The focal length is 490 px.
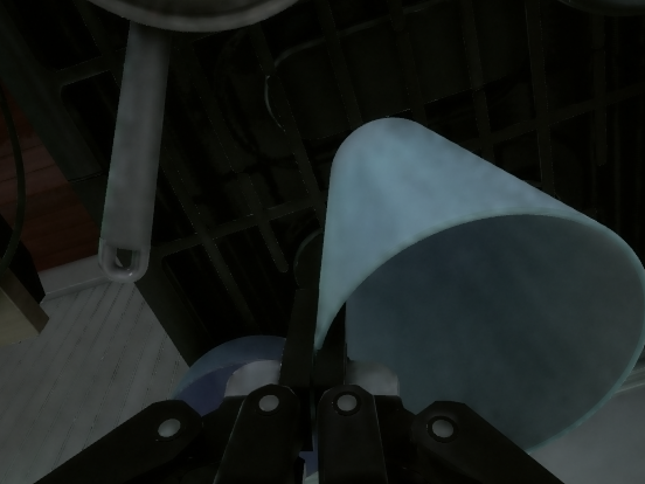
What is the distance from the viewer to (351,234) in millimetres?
128

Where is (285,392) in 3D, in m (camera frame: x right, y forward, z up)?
(-0.007, 0.100, -0.031)

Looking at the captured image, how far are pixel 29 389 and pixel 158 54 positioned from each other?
0.967 metres

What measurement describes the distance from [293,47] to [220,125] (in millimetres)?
91

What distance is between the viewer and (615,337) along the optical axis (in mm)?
131

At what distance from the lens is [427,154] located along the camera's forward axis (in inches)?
5.84

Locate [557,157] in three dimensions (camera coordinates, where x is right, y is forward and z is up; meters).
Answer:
(0.242, 0.485, 0.087)

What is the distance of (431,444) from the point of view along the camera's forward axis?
87 millimetres

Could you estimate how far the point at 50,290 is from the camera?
52.68 inches

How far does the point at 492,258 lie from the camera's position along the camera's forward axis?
18.9 centimetres

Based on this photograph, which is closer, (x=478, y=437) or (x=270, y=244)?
(x=478, y=437)

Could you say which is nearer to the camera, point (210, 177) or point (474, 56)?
point (474, 56)

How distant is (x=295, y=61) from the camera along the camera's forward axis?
1.304 ft

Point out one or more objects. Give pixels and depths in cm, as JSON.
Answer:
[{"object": "pot", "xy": [126, 166], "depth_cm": 28.7}]

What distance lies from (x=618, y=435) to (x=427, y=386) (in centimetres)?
52.6

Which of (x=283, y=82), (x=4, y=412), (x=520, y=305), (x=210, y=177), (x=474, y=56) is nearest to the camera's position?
(x=520, y=305)

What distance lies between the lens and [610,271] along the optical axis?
0.126 meters

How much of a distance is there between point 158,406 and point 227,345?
13.75 inches
